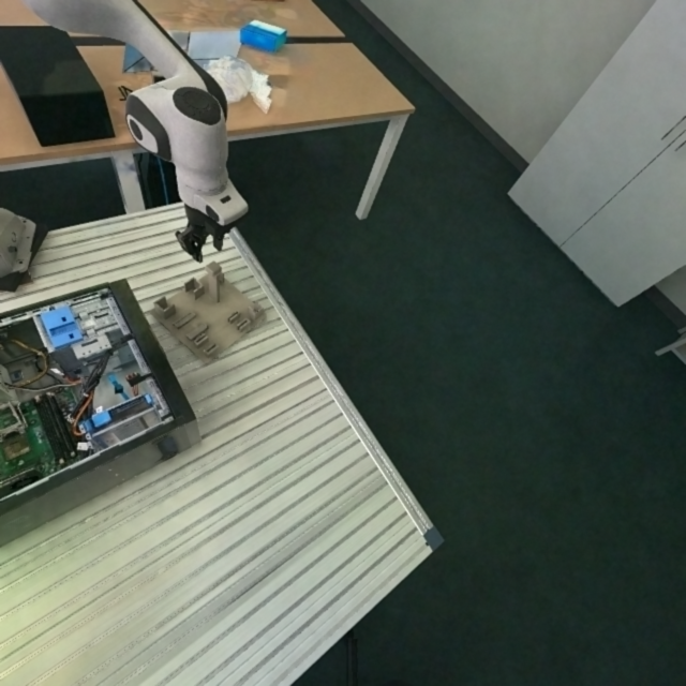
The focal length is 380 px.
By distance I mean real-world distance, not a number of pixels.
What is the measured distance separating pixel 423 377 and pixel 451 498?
615 millimetres

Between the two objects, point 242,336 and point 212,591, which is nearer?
point 212,591

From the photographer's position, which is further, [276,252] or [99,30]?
[276,252]

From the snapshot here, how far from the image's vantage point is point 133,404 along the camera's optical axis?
0.721 m

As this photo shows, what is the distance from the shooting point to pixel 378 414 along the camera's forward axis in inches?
74.47

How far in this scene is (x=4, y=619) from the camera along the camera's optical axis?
0.649 meters

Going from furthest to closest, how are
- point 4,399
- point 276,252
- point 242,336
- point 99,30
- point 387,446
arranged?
point 276,252 > point 387,446 > point 242,336 > point 4,399 > point 99,30

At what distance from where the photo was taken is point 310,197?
2.506 meters

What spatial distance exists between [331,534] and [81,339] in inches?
25.82

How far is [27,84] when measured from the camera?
43.24 inches

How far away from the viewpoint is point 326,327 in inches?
80.92

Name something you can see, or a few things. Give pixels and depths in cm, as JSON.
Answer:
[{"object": "disk drive", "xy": [92, 429], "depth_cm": 68.4}, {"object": "grey brown parts holder", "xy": [202, 328], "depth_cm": 97.9}, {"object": "black box", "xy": [47, 104], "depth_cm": 111.8}, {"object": "blue box", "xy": [255, 28], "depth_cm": 177.7}, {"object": "plastic bag", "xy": [230, 70], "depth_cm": 153.1}]

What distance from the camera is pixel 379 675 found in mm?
1394

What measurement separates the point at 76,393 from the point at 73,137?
913 mm

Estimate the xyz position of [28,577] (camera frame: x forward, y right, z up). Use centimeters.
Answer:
(69.0, -57.2, -42.6)

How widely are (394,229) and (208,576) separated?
2.280 metres

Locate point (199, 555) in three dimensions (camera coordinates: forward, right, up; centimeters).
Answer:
(76.2, -28.7, -42.7)

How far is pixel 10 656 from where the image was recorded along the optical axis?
630 mm
